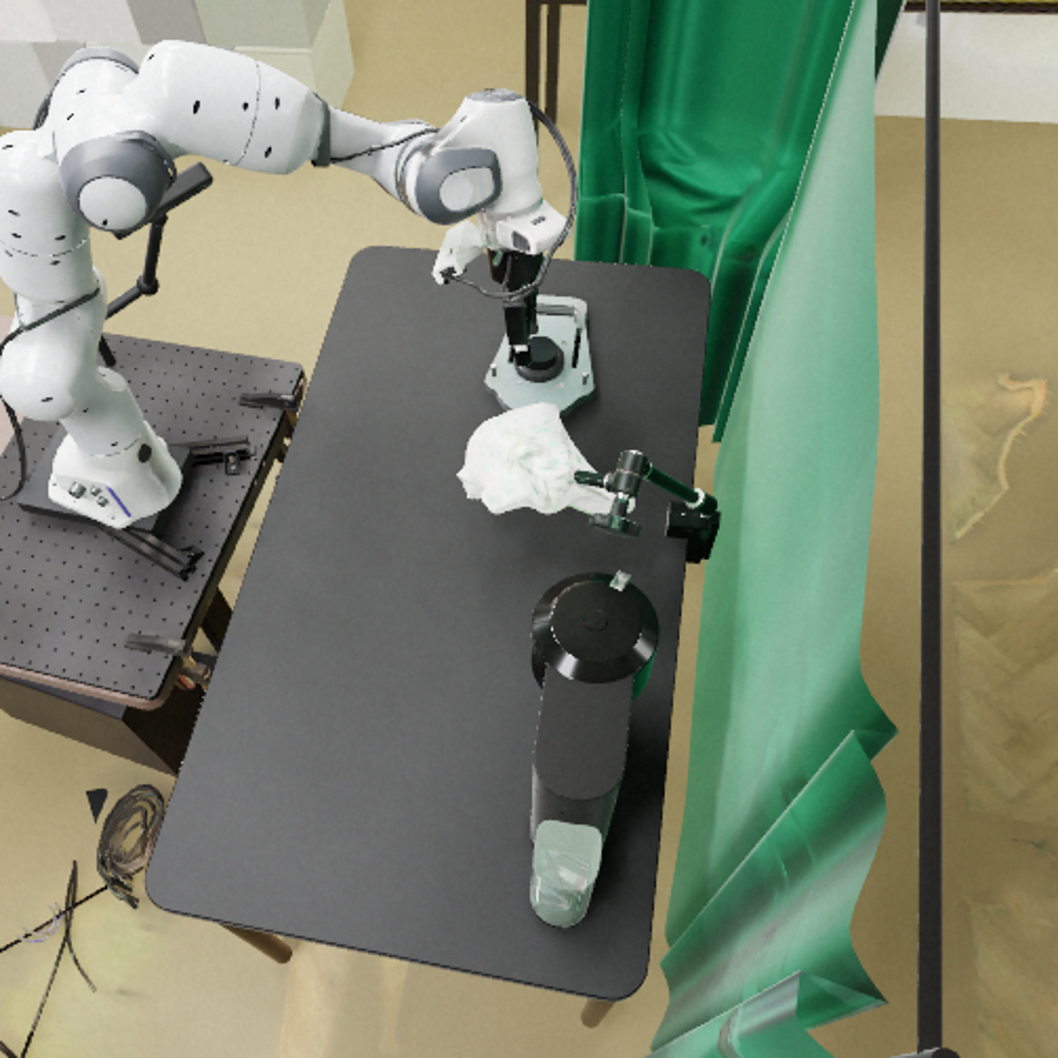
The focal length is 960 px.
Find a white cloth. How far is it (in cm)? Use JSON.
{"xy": [526, 451], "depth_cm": 135.4}
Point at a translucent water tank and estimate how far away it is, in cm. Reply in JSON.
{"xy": [571, 878], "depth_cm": 106.3}
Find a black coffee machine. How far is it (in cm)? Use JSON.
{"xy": [589, 688], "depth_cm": 109.9}
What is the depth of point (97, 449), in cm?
143.8
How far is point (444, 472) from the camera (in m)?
1.626
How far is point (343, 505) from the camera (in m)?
1.610
